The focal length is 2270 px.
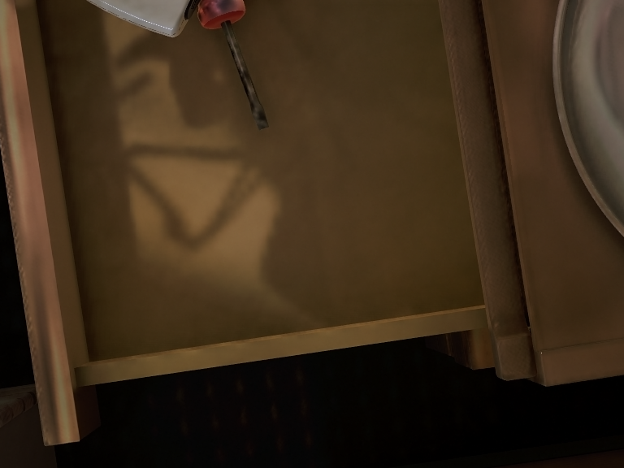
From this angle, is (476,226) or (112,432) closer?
(476,226)

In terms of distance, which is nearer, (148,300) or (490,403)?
(148,300)

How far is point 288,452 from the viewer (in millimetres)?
1916

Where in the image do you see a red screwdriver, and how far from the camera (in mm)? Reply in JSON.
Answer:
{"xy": [229, 15], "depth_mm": 1335}

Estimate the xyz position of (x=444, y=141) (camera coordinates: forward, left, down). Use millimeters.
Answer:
(1377, -80, -56)

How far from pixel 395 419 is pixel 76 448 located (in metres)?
0.270

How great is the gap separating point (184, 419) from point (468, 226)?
1.962 ft

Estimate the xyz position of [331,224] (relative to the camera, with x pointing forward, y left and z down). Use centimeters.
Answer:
(137.5, -1.2, -0.6)

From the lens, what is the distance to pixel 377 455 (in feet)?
6.291

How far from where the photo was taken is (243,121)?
4.513 feet

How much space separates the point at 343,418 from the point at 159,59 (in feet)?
2.012

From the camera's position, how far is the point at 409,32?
1378mm

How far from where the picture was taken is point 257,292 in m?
1.373

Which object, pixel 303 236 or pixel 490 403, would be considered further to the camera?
pixel 490 403

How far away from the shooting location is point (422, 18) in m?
1.379

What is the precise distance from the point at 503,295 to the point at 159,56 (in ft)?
0.933

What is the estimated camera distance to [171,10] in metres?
1.146

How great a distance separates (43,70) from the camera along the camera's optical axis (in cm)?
135.7
